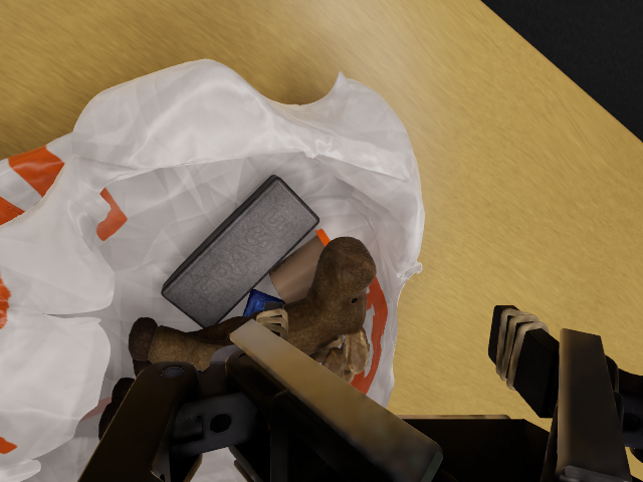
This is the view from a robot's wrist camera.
Depth comparison of the dark grey duster seen at x=255, y=244 and the spot at pixel x=309, y=393: the farther is the dark grey duster seen at x=255, y=244.
From the camera's viewpoint, the farther of the spot at pixel x=162, y=475 and the spot at pixel x=360, y=127 is the spot at pixel x=360, y=127.
In the real scene, the spot at pixel x=8, y=128 and the dark grey duster seen at x=255, y=244 are separated by 19.0 cm, point to point.
The camera is separated from the spot at pixel x=608, y=272 by 46.1 cm.
The spot at pixel x=373, y=358 appears at a camera distance of 39.0 cm.
Looking through the camera, the spot at pixel x=8, y=128 is about 29.9 cm away.
